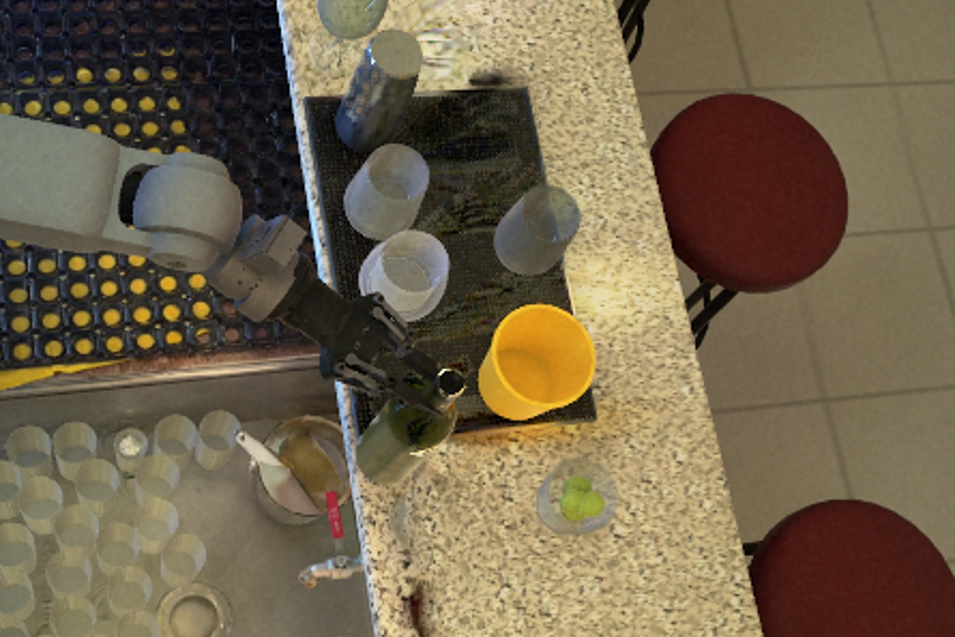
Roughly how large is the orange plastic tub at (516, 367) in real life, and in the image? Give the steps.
Physical size: about 14.3 cm
Opposite edges: (516, 420), (562, 311)
Apparent size = sqrt((562 - 516)^2 + (420 - 311)^2) = 118 px
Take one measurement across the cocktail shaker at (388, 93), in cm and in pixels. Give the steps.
Physical size: about 7.4 cm
Opposite edges: (350, 78), (409, 102)
Apparent size = sqrt((409 - 350)^2 + (102 - 78)^2) = 64 px
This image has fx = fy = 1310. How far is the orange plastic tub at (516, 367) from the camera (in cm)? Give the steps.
Depth = focal length * physical size / apparent size = 1310 * 14.3 / 118 = 158.8 cm
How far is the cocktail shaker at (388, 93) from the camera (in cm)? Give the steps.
Depth = focal length * physical size / apparent size = 1310 * 7.4 / 64 = 151.5 cm
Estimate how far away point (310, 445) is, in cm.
206.3
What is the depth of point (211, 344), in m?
1.796
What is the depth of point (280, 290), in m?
1.154
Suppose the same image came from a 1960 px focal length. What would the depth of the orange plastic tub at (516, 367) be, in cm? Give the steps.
Depth = focal length * physical size / apparent size = 1960 * 14.3 / 118 = 237.5 cm
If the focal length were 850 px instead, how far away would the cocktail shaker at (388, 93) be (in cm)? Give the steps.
Depth = focal length * physical size / apparent size = 850 * 7.4 / 64 = 98.3 cm
